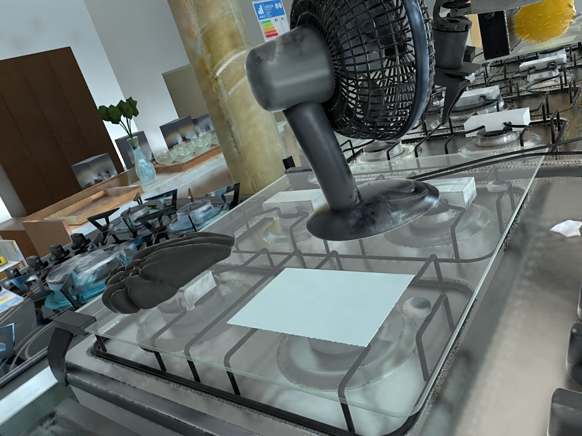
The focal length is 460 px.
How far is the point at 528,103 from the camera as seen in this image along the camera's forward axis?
0.950 m

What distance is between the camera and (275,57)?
412 millimetres

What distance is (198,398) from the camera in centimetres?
38.3

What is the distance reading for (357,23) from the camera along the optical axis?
38.1cm

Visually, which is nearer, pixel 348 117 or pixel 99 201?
pixel 348 117

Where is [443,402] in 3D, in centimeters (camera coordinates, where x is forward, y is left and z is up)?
(30.5, -10.1, -12.2)

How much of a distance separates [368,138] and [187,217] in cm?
50.9

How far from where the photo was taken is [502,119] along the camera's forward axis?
72.7 centimetres

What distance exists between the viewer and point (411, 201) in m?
0.479

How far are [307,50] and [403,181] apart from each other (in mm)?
191

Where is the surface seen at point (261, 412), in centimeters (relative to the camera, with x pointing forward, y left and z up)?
(35.4, 2.3, -15.0)

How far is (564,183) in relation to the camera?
55.1cm

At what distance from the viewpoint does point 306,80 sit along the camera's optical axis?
0.421 metres

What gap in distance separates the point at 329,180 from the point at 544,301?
0.226 meters

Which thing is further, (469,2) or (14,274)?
(469,2)

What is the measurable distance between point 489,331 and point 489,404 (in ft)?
0.238

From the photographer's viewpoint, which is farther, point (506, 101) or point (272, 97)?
point (506, 101)
